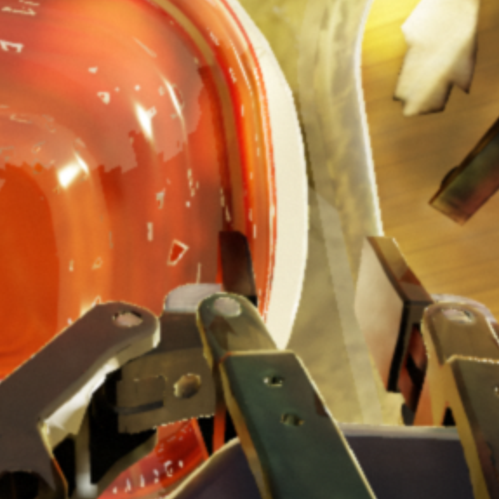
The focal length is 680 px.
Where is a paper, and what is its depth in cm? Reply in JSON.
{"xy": [419, 86], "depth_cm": 110.6}
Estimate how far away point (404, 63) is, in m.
1.091
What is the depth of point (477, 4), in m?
1.049
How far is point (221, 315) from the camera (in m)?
0.123
